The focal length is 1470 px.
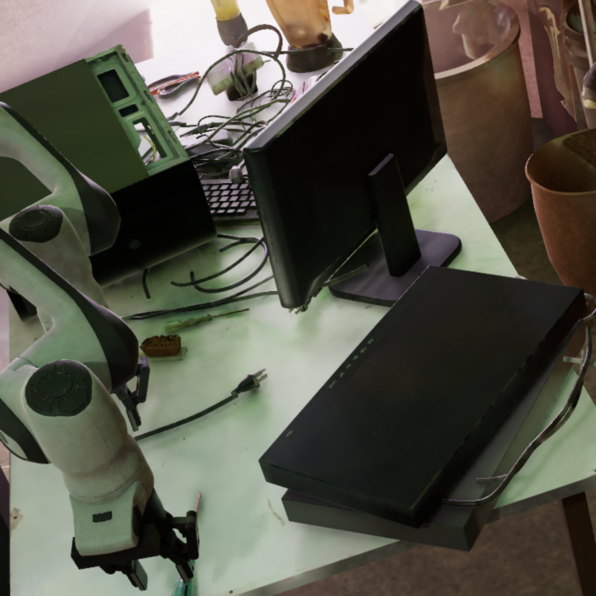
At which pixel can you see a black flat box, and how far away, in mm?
[462,331], 1900 mm

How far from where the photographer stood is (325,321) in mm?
2175

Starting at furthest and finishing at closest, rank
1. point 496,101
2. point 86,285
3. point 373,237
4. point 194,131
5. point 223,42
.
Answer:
point 496,101 → point 223,42 → point 194,131 → point 373,237 → point 86,285

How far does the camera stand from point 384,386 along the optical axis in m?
1.85

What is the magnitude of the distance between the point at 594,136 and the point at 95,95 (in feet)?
4.63

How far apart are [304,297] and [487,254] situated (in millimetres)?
311

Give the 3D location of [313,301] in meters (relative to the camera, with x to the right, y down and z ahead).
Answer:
(0.023, 0.005, 2.229)

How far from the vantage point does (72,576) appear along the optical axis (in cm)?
185.3

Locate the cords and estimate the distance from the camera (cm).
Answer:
(472, 504), 168.6 cm

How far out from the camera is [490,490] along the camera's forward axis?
1724 millimetres

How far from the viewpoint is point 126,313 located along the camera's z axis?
2.34 metres

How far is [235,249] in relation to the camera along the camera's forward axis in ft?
7.94

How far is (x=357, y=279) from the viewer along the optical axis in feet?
7.29

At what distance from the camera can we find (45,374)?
1.49m

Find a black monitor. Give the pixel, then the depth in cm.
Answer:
(342, 193), 206.7 cm

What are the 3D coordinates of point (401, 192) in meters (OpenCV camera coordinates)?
(0.153, -0.156, 2.161)

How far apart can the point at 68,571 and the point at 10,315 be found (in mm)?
682

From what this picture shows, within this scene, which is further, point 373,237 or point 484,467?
point 373,237

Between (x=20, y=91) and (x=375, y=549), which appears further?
(x=20, y=91)

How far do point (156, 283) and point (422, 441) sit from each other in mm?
783
